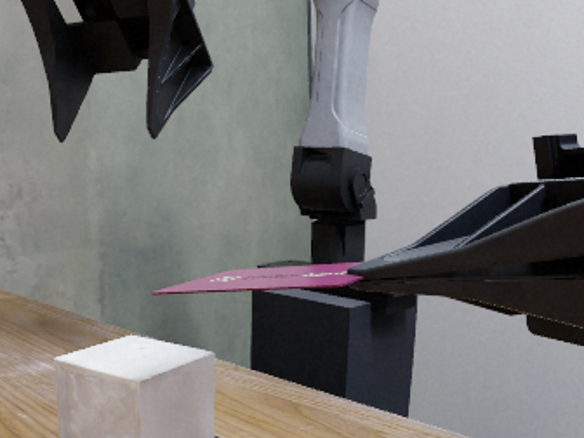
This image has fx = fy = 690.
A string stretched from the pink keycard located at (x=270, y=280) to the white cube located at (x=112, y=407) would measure 9.4 cm.
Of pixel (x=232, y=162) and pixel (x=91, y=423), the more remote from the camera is pixel (x=232, y=162).
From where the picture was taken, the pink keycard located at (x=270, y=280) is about 25.4 cm away.
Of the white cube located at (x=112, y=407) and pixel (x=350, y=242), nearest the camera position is the white cube located at (x=112, y=407).
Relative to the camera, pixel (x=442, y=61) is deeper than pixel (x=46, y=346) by 77.7 cm.
